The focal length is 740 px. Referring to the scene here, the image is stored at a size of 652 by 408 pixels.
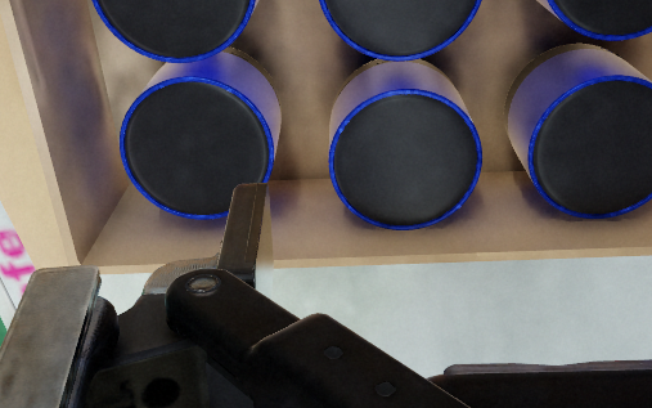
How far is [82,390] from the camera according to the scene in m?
0.096

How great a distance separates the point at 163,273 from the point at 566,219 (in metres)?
0.214

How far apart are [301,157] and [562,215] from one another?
0.118 m

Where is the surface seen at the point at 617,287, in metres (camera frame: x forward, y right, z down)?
(0.382, 0.150, 0.043)

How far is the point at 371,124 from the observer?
279 millimetres

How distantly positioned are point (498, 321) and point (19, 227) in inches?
9.73

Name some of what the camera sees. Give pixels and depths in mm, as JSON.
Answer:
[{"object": "speaker", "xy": [416, 149], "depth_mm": 283}]

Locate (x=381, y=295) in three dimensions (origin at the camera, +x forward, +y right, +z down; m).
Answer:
(0.386, 0.029, 0.047)

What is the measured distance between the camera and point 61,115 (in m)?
0.278

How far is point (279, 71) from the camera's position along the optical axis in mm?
326

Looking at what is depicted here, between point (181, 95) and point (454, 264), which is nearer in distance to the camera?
point (181, 95)

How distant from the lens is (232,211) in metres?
0.141

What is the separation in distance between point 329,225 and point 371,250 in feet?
0.087

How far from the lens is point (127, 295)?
388mm

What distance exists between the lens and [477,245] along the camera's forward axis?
28.6 centimetres

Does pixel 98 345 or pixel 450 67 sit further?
pixel 450 67

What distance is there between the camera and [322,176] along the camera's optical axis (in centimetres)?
34.8

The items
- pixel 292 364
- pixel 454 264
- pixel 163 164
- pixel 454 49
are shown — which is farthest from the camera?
pixel 454 264
